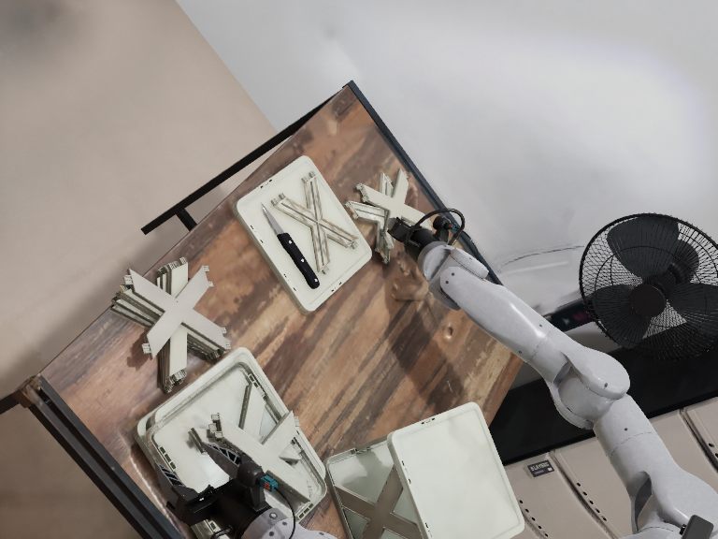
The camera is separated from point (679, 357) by 2.75 m.
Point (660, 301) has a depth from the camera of 2.68 m.
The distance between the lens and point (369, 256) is 2.24 m.
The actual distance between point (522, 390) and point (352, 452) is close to 1.54 m.
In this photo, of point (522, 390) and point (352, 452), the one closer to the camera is point (352, 452).
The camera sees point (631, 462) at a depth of 1.85 m.
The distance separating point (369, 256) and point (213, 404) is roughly 0.57 m.
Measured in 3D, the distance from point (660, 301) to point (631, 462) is 0.90 m.
